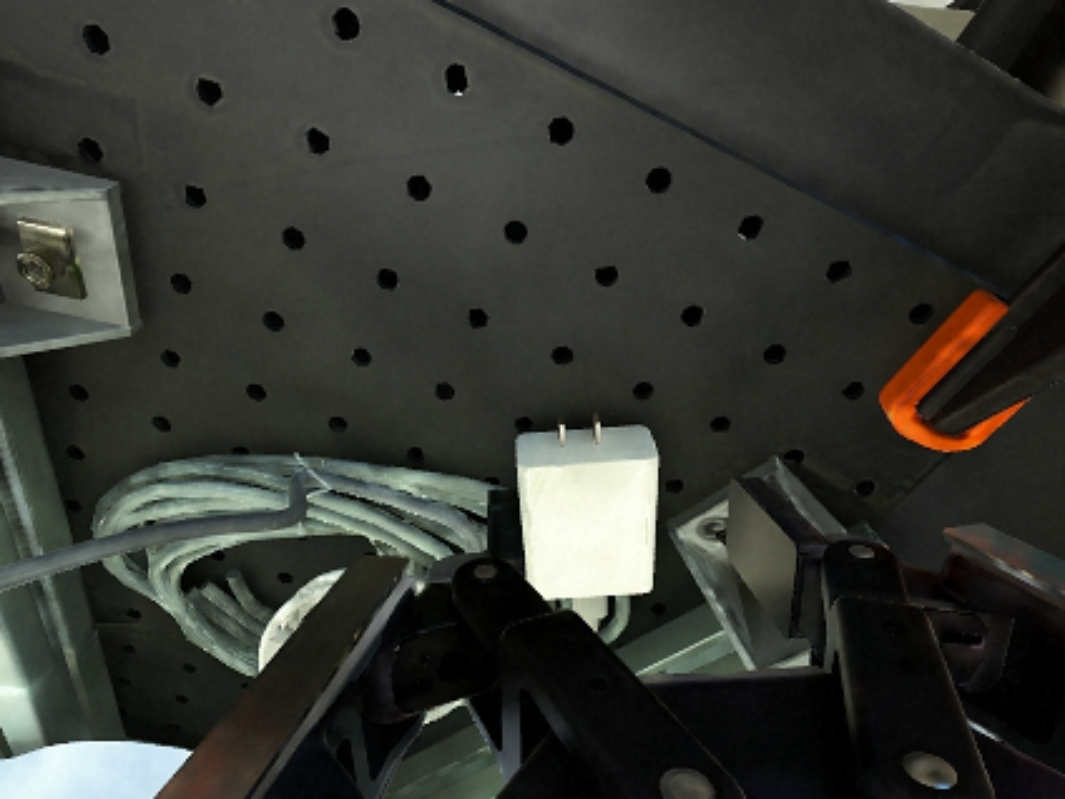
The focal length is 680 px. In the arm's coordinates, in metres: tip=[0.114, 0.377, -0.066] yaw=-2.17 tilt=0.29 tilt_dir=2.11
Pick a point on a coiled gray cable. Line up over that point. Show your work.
Coiled gray cable: at (222, 506)
Going straight down, the gripper lands at: (618, 473)
Offset right in the image ≈ -0.116 m
Offset up in the image ≈ -0.016 m
Image right, in the arm's axes = (cos(yaw), sin(yaw)) = (cos(-2.17), sin(-2.17)) = (-0.564, -0.826)
Image up, in the arm's axes = (-sin(yaw), cos(yaw)) = (0.826, -0.564)
Move = offset right × image right + offset up × image up = -0.116 × (-0.564, -0.826) + (-0.016) × (0.826, -0.564) = (0.052, 0.105) m
Goal = tip + move = (0.114, 0.377) + (0.052, 0.105) = (0.166, 0.482) m
Distance to move = √(0.052² + 0.105²) = 0.117 m
Lined up to begin with (within 0.02 m)? 0.117 ≥ 0.02, so no
